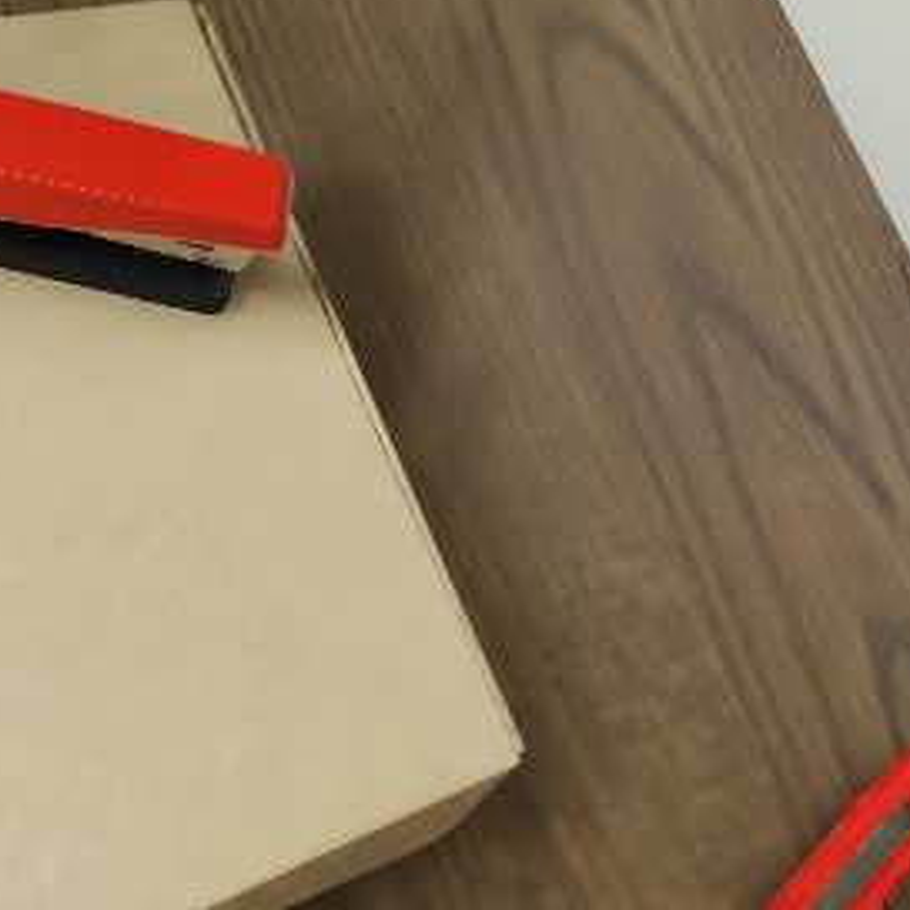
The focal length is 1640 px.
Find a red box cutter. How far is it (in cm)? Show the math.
Location: (874, 844)
Endpoints: (839, 826), (903, 879)
Size in the image = sqrt((903 - 839)**2 + (879 - 826)**2) = 83 px
Physical size ~ 2.5 cm
Depth = focal length * physical size / size in the image = 1640 * 2.5 / 83 = 49.4 cm
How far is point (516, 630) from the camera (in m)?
0.474
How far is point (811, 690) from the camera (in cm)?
51.3
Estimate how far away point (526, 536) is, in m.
0.490
